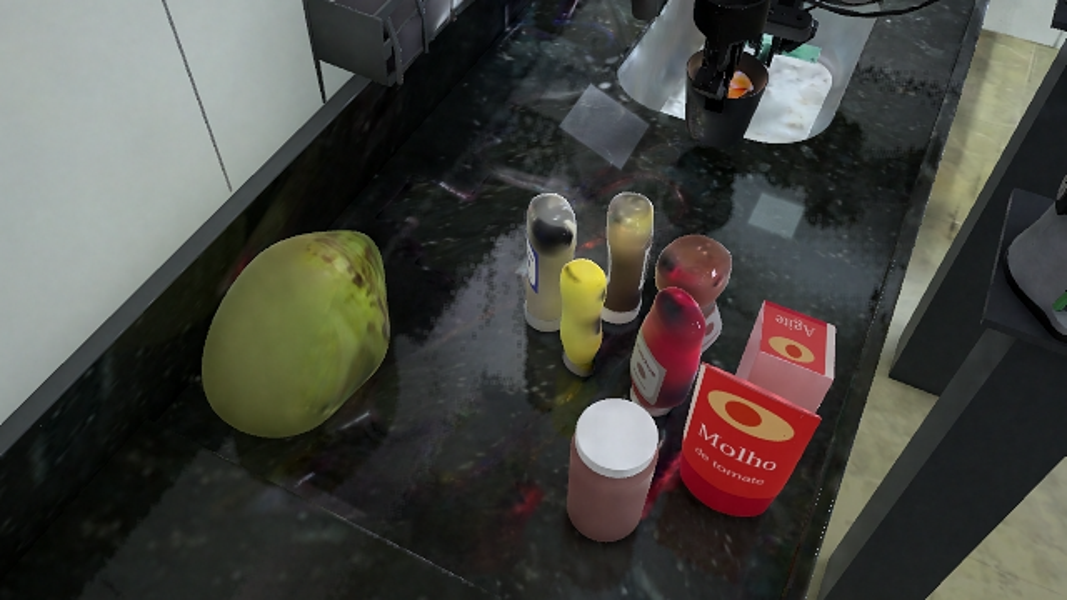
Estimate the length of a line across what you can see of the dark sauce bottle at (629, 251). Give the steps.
Real size ≈ 4.1 cm
Opposite edges: (607, 251), (649, 252)
Size in pixels = sqrt((649 - 607)^2 + (252 - 251)^2) = 42 px
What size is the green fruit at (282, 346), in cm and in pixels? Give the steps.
Real size ≈ 22.2 cm
Opposite edges: (216, 413), (378, 251)
Size in pixels = sqrt((378 - 216)^2 + (413 - 251)^2) = 229 px
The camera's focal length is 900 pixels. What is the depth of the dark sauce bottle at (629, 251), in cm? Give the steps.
Depth = focal length * real size / size in pixels = 900 * 4.1 / 42 = 87.9 cm
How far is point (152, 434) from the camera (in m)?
0.85
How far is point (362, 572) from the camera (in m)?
0.77
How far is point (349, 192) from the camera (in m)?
1.05
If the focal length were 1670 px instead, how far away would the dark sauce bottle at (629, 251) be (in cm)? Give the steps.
Depth = focal length * real size / size in pixels = 1670 * 4.1 / 42 = 163.0 cm
